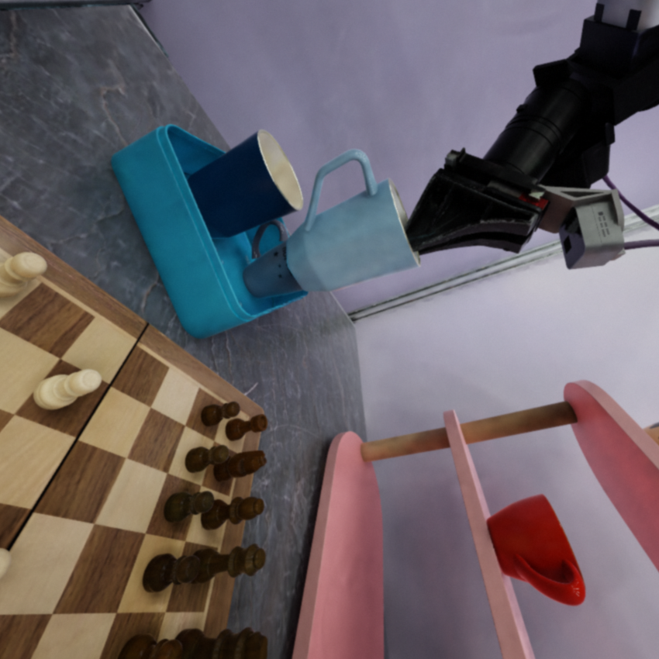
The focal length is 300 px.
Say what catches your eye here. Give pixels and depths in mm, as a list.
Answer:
- light blue mug [384,250]: 237 mm
- dark blue mug [248,191]: 279 mm

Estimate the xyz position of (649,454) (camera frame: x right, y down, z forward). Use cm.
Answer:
(29.1, 10.9, 25.8)

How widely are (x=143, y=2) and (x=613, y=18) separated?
1.781ft

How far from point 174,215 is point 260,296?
0.15 meters

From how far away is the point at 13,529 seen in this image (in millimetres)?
139

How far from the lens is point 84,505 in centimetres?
16.2

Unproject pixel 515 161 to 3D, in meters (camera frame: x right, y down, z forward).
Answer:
(0.166, -0.150, 0.236)

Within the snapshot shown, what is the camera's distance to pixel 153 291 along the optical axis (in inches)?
10.34

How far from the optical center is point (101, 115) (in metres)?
0.26

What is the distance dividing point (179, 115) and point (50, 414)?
1.250 feet

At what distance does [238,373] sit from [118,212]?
0.18 metres

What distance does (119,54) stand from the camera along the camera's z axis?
30.0 cm

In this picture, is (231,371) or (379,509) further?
(379,509)

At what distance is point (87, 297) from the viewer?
0.611 ft

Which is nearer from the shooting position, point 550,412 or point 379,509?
point 550,412

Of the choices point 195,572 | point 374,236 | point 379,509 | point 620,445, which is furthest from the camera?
point 379,509

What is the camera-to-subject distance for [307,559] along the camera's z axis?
0.35 meters

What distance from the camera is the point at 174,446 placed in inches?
8.38
